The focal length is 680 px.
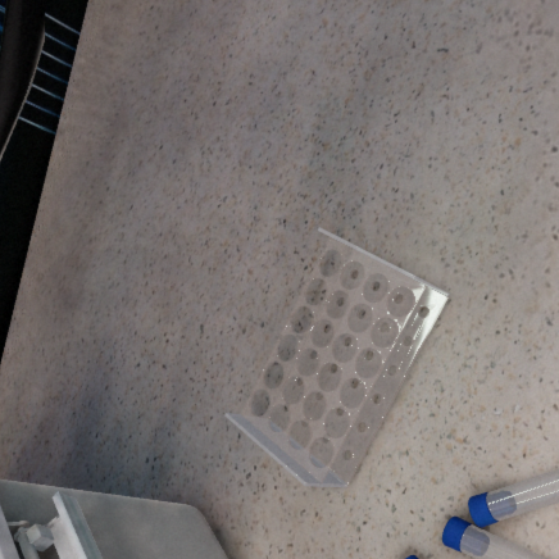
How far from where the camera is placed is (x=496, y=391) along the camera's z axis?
1.149 feet

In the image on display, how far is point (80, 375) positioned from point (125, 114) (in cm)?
24.4

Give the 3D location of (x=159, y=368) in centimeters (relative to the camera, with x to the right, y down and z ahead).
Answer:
(-9.3, 7.0, 53.5)

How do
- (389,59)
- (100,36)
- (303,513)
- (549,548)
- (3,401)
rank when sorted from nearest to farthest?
(549,548)
(303,513)
(389,59)
(3,401)
(100,36)

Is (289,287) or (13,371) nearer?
(289,287)

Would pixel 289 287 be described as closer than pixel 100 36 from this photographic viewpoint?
Yes

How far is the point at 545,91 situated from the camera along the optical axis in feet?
1.240

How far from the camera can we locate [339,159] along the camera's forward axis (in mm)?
467

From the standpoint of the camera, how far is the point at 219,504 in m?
0.458

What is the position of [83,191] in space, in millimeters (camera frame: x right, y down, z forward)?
(-185, -83, 672)

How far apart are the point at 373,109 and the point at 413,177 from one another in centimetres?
6.4

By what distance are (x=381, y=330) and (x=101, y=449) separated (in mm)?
276

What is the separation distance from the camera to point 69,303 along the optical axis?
0.641 metres

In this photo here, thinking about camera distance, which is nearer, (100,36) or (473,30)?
(473,30)

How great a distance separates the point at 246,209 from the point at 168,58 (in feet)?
0.661

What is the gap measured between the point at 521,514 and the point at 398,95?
27.0 cm

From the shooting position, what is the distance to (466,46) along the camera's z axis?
42.2cm

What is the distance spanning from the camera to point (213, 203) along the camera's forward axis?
21.35 inches

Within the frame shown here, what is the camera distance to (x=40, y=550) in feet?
1.072

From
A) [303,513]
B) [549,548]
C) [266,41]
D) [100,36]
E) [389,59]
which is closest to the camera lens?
[549,548]

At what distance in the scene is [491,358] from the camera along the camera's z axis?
357 millimetres

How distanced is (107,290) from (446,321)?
0.334 m

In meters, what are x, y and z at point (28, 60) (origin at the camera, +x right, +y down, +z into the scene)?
(-0.029, -0.026, 0.085)
